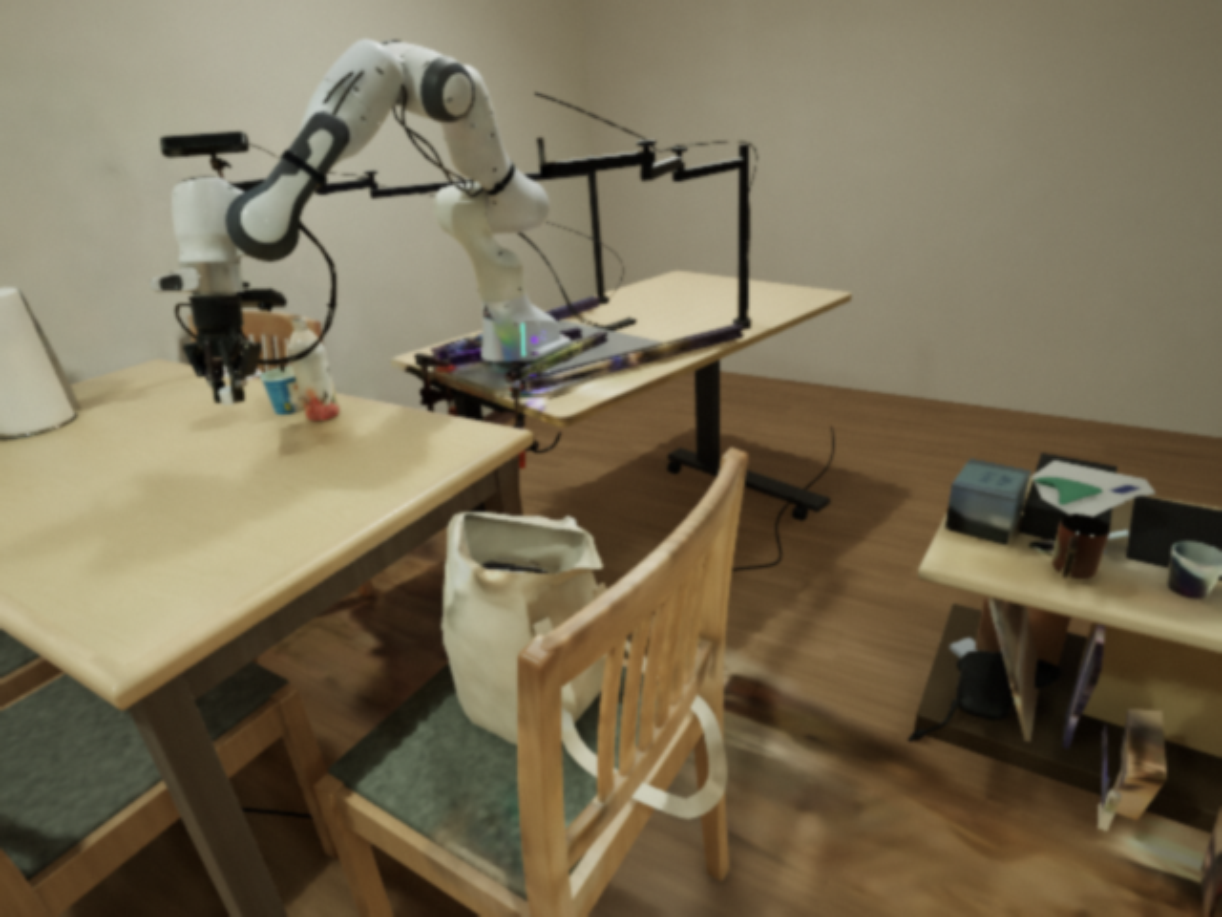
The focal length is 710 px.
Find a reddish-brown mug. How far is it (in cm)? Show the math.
Location: (1079, 558)
Edge pixels: (1073, 578), (1087, 515)
Size in the image = sqrt((1087 - 1073)^2 + (578 - 515)^2) = 65 px
Physical size ≈ 12.2 cm
Depth = focal length * physical size / size in the image = 710 * 12.2 / 65 = 133.3 cm
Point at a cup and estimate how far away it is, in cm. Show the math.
Location: (1190, 579)
Edge pixels: (1190, 597), (1199, 542)
Size in the image = sqrt((1199 - 1190)^2 + (597 - 542)^2) = 56 px
Physical size ≈ 10.4 cm
Depth = focal length * physical size / size in the image = 710 * 10.4 / 56 = 131.9 cm
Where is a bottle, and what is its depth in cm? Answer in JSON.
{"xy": [317, 405], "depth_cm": 143.5}
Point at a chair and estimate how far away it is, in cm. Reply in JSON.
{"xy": [434, 799], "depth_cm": 101.9}
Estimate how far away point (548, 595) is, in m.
1.093
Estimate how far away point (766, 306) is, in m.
2.091
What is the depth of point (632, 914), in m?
1.273
